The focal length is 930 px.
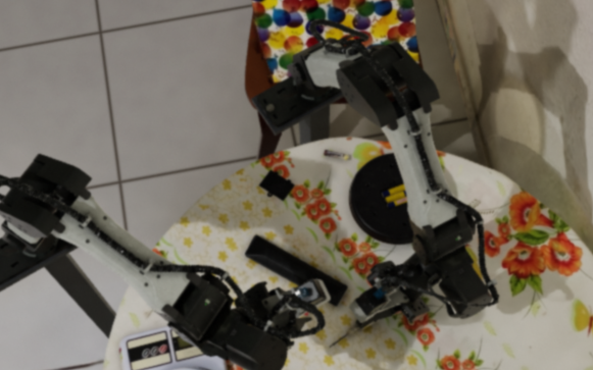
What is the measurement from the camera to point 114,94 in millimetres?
2451

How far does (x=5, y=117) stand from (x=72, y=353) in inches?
26.19

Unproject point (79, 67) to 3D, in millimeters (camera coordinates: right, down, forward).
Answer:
(-579, -312, 2484)

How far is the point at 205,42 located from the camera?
8.217 feet

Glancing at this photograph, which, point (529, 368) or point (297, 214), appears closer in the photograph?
point (529, 368)

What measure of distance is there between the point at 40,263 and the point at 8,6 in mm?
1247

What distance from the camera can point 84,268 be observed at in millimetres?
2268

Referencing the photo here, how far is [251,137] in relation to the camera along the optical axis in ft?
7.853

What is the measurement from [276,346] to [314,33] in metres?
0.507

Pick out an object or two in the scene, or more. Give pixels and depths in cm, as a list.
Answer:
- long black bar (305, 271): 151.6 cm

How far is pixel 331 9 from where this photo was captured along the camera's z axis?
2.033 metres

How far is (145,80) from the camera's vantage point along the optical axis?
246.5cm

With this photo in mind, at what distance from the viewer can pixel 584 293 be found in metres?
1.510

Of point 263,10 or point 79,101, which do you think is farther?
point 79,101

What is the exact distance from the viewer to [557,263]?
5.019 feet

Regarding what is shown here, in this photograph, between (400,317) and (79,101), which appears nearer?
(400,317)

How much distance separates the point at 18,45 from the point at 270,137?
2.822 feet

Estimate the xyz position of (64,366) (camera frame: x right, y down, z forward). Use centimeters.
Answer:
(-54.4, 42.7, 217.6)
